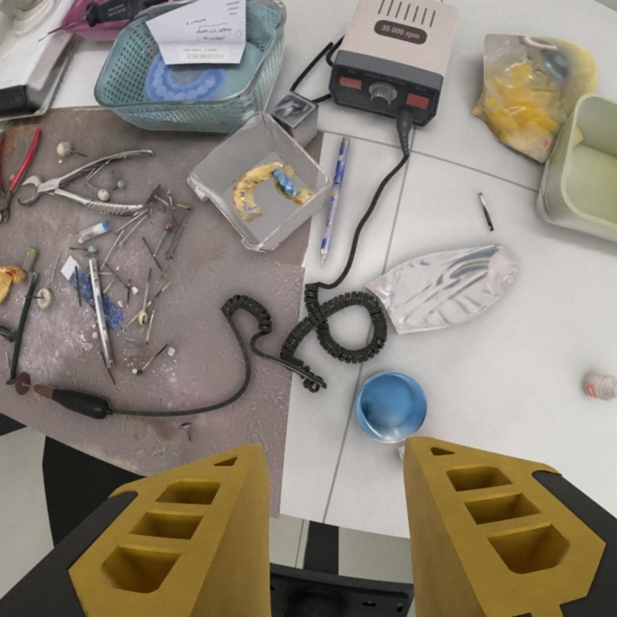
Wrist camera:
Query: Euclidean distance, fingertips → the pen at (335,193)? (Unit: cm) Roughly is fine. Just the number.
Result: 30
Query: Euclidean distance, fingertips → the blue plastic cup at (391,414)? (Unit: cm) Roughly is fine. Just the number.
Result: 27
Query: Euclidean distance, fingertips → the crumpled plastic bag at (429,279)? (Unit: cm) Roughly is fine. Just the number.
Result: 27
Query: Euclidean distance, fingertips → the black coiled cord at (302,330)? (Unit: cm) Roughly is fine. Just the number.
Result: 25
Query: Euclidean distance, fingertips → pixel (196,210)? (Unit: cm) Roughly is fine. Just the number.
Result: 33
Query: Euclidean distance, fingertips → pixel (129,321)? (Unit: cm) Roughly is fine. Just the number.
Result: 34
Query: how far in front of the tool tip is pixel (189,320), along the approach
(Unit: cm) Roughly is fine. Just the number.
Result: 26
Query: Pixel (189,320) is to the right of the end effector, true?
Result: Nope
